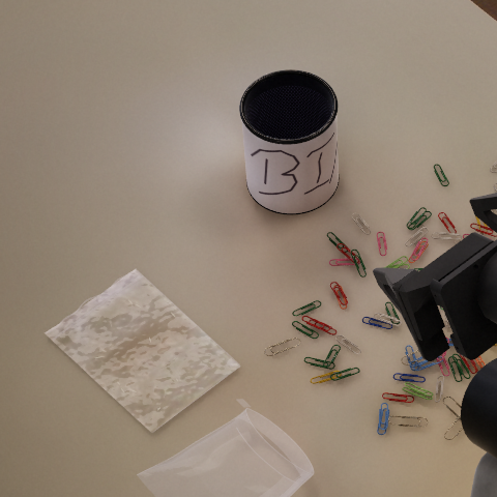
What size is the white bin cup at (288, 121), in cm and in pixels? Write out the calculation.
Actual size ≈ 12.9 cm
Edges: (287, 69), (291, 215)
Size in the image = √((291 − 287)² + (215 − 69)²) = 146 px
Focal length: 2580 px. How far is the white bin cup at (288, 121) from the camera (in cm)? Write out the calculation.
Distance from the camera = focal length × actual size / size in the image = 2580 × 12.9 / 146 = 228.0 cm
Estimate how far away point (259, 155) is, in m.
2.23
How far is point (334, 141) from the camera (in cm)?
224.5
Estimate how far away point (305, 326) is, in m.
2.20
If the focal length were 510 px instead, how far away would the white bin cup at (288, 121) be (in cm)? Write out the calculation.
Distance from the camera = focal length × actual size / size in the image = 510 × 12.9 / 146 = 45.1 cm
